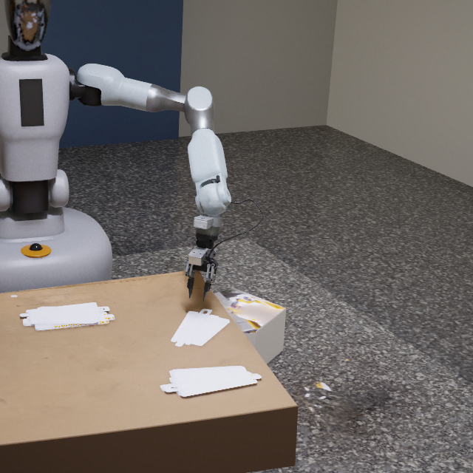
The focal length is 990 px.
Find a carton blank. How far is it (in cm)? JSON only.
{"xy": [55, 315], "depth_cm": 291.0}
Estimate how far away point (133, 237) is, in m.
4.090
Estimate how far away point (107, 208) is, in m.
4.402
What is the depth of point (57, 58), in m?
3.107
